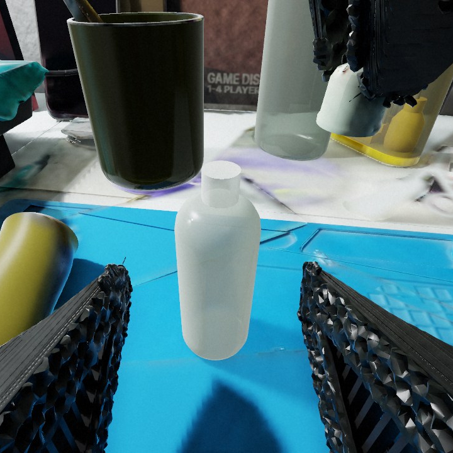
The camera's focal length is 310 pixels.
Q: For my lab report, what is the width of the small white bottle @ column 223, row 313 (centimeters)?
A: Roughly 2.5 centimeters.
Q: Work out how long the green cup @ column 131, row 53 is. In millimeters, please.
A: I'd guess 126 millimeters.
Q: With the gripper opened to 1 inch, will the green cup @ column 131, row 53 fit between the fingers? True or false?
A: False
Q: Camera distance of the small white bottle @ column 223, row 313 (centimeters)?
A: I'd estimate 10.3 centimeters.
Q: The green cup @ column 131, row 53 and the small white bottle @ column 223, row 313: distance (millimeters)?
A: roughly 144 millimeters
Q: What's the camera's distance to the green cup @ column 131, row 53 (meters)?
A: Depth: 0.167 meters.
